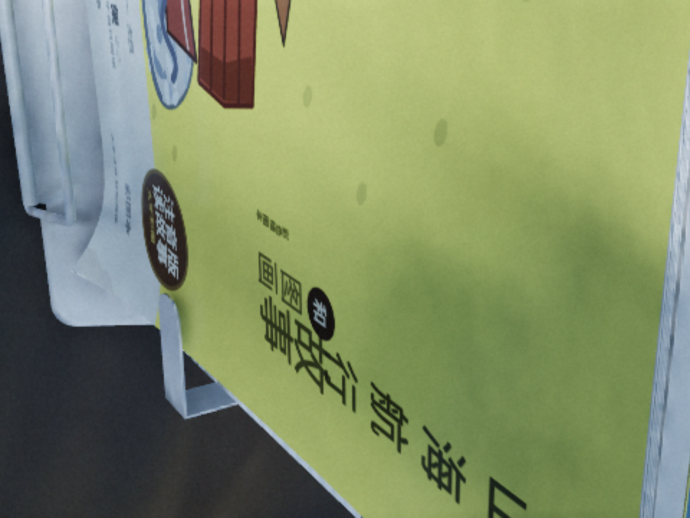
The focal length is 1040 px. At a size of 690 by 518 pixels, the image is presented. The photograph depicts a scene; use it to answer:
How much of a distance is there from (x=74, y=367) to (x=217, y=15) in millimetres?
180

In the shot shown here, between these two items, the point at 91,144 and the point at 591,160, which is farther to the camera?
the point at 91,144

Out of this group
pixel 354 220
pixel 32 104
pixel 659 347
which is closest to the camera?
pixel 659 347

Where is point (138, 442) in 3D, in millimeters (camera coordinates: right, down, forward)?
(-78, 69, 391)

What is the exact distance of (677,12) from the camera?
5.03 inches

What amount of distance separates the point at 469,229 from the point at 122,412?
0.24 m

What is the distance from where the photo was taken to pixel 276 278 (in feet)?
0.80

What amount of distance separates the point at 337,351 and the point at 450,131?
0.07 meters

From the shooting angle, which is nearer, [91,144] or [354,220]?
[354,220]

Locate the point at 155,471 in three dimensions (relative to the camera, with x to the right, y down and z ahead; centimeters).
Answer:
(-7.2, 8.1, 39.6)

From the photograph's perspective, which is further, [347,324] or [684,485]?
[347,324]

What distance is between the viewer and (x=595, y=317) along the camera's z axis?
0.15 metres

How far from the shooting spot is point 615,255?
146mm

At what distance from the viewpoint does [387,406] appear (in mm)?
211

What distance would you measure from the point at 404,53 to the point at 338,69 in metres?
0.02

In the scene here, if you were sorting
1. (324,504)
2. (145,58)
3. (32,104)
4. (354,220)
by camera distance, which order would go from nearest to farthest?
(354,220), (145,58), (32,104), (324,504)

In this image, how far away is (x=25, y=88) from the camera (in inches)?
13.36

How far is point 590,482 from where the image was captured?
0.528 feet

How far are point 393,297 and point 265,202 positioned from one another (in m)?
0.05

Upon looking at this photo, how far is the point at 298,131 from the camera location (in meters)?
0.22

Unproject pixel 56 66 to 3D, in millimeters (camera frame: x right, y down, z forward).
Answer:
(-82, -54, 293)

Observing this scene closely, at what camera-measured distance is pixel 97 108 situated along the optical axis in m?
0.34
